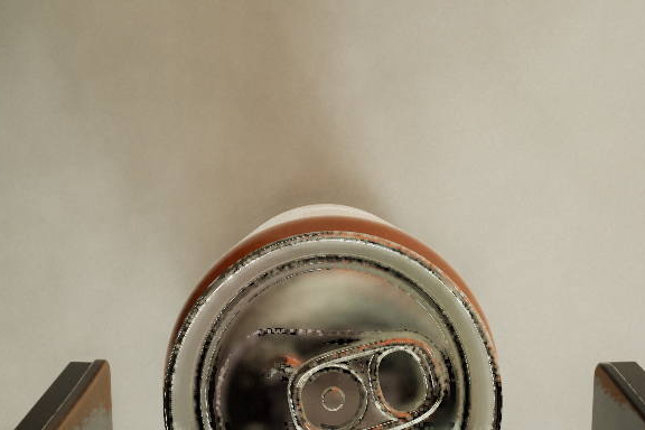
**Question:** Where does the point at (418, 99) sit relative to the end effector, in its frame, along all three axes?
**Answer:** 0.8 inches to the right; 1.9 inches up; 3.1 inches forward

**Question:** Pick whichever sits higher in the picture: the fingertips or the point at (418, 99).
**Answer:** the point at (418, 99)

